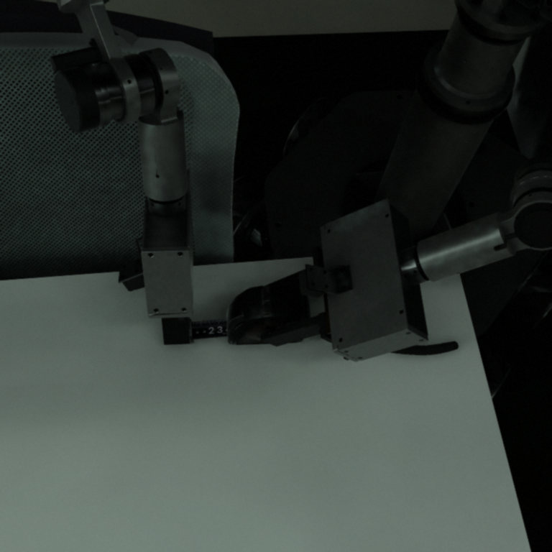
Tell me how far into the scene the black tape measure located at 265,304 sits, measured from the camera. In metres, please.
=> 0.751 m.
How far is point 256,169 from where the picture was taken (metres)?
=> 1.825 m.
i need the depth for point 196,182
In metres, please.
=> 0.805 m.
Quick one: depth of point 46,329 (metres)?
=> 0.815 m.
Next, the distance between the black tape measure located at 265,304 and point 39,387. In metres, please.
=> 0.268 m.
